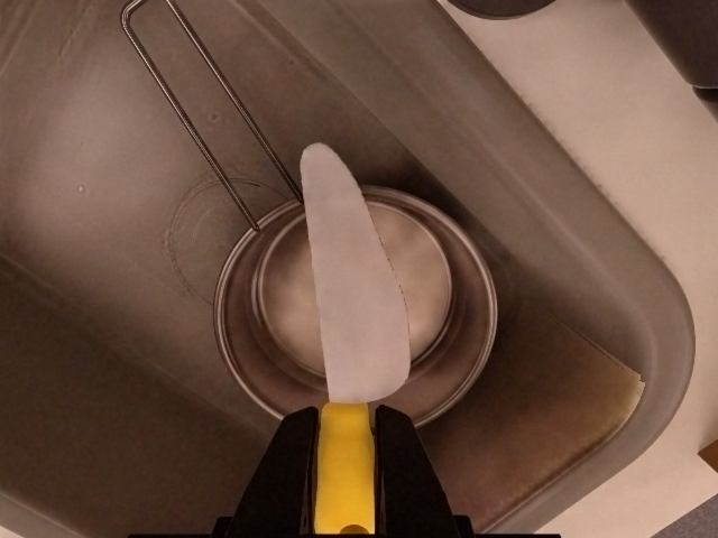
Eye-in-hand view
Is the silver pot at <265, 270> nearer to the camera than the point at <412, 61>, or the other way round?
the point at <412, 61>
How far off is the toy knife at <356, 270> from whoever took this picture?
4.4 in
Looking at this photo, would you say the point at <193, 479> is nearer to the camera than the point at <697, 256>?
no
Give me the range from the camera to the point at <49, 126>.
5.7 in
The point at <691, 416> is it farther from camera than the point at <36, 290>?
no
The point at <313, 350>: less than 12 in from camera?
yes
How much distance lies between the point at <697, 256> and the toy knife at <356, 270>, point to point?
3.3 in
